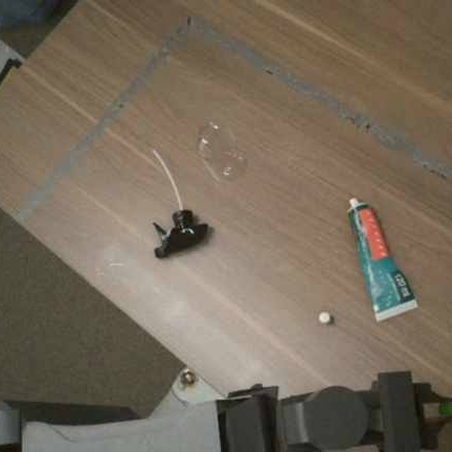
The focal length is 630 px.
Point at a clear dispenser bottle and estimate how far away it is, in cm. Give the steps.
Position in the image: (212, 147)
Edges: (204, 162), (237, 140)
Span in the image = √((237 − 204)² + (162 − 140)²) = 40 px
Real span ≈ 5.9 cm
Distance = focal length × real span / span in the image = 630 × 5.9 / 40 = 92.9 cm
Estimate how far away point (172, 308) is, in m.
0.954
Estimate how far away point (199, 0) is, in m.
1.114
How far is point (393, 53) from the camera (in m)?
1.015
